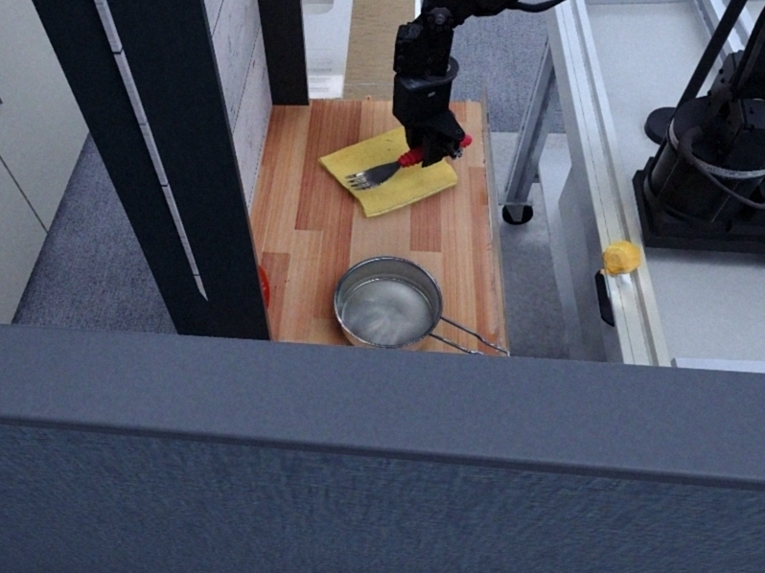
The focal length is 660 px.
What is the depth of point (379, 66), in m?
1.02
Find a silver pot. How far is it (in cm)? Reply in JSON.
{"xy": [409, 306], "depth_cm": 63.5}
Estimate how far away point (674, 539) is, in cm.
39.1
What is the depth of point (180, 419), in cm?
33.5
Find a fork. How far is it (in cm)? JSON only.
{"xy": [378, 175], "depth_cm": 68.4}
